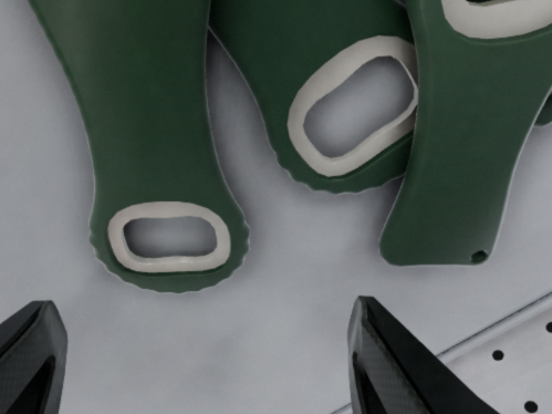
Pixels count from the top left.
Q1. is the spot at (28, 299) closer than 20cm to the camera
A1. Yes.

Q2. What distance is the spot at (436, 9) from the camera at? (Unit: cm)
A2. 8.6cm.

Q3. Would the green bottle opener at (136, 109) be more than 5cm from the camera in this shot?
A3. Yes.

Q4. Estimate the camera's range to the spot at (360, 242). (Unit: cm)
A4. 14.0cm.

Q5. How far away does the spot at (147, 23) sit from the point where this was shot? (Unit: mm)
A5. 78mm.

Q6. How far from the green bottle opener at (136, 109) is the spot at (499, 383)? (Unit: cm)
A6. 19.1cm.

